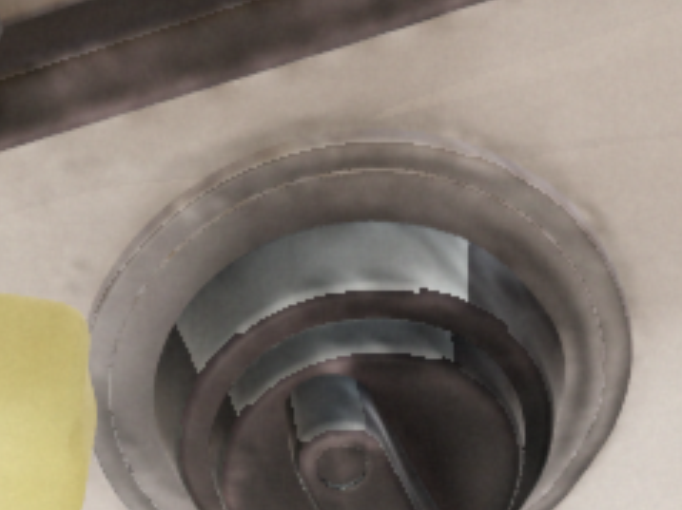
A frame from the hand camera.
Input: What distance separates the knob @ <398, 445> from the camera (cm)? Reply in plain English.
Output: Estimated at 15.6cm.
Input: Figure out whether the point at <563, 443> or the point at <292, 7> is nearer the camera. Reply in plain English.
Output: the point at <292, 7>
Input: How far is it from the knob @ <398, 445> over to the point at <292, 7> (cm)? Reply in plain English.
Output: My estimate is 3.8cm.
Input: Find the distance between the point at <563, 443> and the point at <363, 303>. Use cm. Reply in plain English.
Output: My estimate is 3.0cm.
